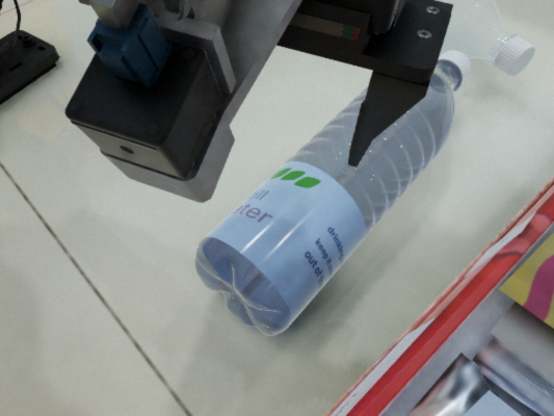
Which is the more distant of point <158, 31> and point <287, 156>?
Answer:
point <287, 156>
Point <123, 33> or point <299, 399>, farther from camera?
Answer:
point <299, 399>
Point <285, 127> and point <383, 115>: which is further from the camera?
Answer:
point <285, 127>
Find the depth of point <336, 307>. In millimeters, please. Just the number.
Answer:
330
